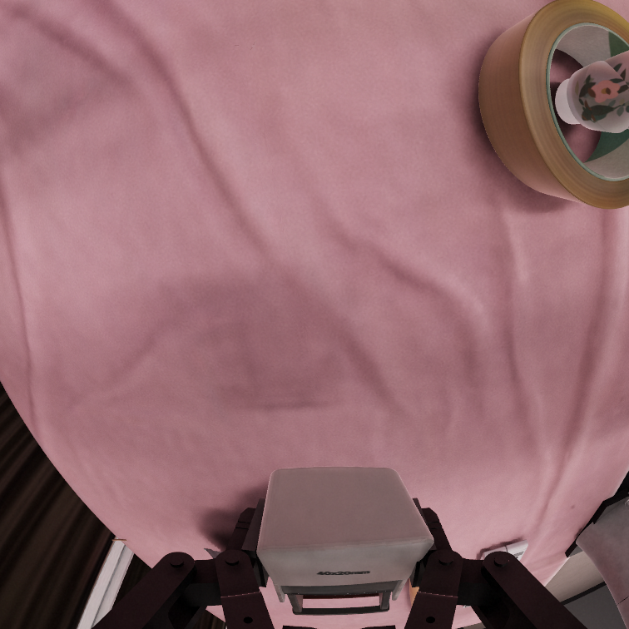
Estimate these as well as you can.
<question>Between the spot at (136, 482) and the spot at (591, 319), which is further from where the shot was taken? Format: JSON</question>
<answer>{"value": "spot at (136, 482)"}</answer>
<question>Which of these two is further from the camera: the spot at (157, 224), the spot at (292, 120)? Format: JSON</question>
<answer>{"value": "spot at (157, 224)"}</answer>
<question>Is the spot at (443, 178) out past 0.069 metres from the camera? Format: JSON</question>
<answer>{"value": true}</answer>
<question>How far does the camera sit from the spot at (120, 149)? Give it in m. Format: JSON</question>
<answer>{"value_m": 0.17}</answer>
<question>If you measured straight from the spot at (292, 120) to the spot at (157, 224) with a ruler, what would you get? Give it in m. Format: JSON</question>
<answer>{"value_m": 0.10}</answer>
